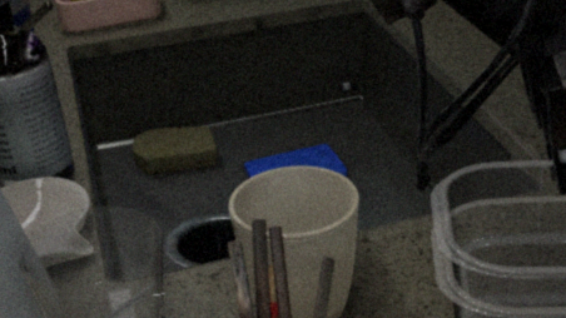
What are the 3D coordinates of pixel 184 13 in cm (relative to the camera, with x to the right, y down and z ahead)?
(-13.0, -19.3, 124.2)

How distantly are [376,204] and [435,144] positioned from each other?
475 mm

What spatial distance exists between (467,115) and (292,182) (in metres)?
0.136

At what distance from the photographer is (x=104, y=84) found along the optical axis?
1215mm

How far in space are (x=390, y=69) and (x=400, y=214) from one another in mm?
222

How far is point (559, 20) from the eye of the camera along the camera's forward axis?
1.820ft

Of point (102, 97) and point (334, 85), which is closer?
point (102, 97)

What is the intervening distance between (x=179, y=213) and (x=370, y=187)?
233mm

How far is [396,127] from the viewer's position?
120.9 cm

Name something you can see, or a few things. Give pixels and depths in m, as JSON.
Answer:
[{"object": "soap bottle", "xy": [35, 147], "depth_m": 0.831}, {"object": "clear plastic container", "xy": [530, 244], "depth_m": 0.635}]

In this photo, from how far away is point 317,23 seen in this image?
1253 millimetres

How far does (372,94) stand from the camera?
1.284 m

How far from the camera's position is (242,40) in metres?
1.236

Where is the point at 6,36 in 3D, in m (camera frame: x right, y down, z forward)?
(-0.235, -0.104, 0.802)

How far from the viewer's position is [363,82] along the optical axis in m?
1.308

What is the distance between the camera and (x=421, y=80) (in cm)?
49.1
